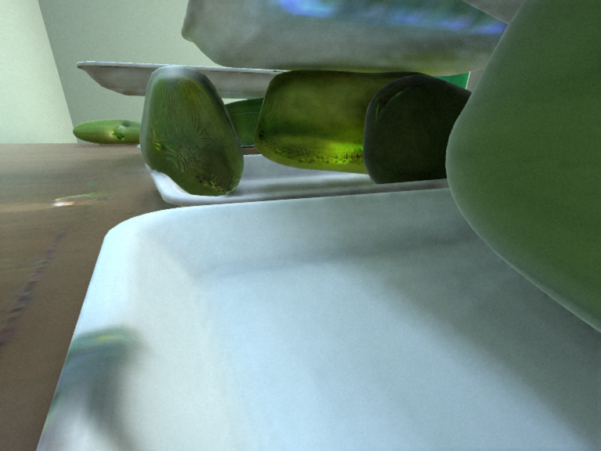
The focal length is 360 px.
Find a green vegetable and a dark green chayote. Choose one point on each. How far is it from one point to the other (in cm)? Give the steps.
Green vegetable: pixel (108, 135), depth ~ 53.1 cm
Dark green chayote: pixel (194, 158), depth ~ 15.8 cm
Gap across the image ~ 26.1 cm
Depth gap = 53.1 - 15.8 = 37.3 cm
Distance = sqrt(gap across the image**2 + depth gap**2) = sqrt(26.1**2 + 37.3**2) = 45.5 cm
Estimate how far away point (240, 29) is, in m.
0.134
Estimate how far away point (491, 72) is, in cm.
6.2
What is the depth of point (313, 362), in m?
0.060
